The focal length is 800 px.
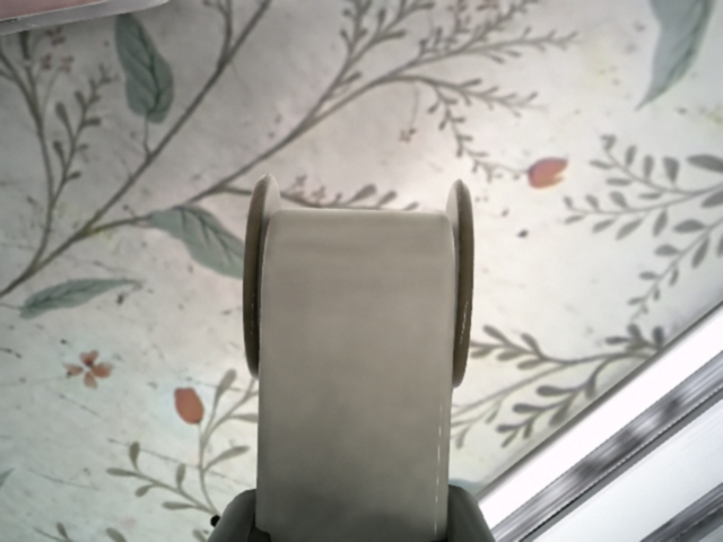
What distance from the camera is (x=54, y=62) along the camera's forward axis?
6.69 inches

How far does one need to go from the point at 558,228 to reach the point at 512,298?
2.0 centimetres

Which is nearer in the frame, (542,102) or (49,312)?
(542,102)

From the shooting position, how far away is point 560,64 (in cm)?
16.7

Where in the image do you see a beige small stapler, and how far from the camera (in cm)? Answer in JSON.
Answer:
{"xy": [374, 325], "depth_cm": 8.5}

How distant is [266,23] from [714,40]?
9.2 cm

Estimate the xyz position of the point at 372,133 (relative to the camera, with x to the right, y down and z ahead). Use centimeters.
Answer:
(0.2, -3.0, 17.4)

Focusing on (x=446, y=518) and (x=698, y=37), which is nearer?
(x=446, y=518)

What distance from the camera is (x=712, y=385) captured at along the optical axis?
198mm

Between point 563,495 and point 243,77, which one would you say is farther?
point 563,495

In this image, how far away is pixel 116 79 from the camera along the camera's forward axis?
17.1 cm

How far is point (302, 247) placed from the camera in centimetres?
8.7

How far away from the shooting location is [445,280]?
86 mm

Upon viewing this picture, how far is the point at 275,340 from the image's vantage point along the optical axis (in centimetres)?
8.6

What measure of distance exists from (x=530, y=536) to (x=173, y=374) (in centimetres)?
10.5

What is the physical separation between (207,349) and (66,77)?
0.070 metres

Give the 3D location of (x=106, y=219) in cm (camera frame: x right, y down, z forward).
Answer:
(-5.9, -1.2, 18.3)

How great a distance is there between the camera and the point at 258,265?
0.091 metres
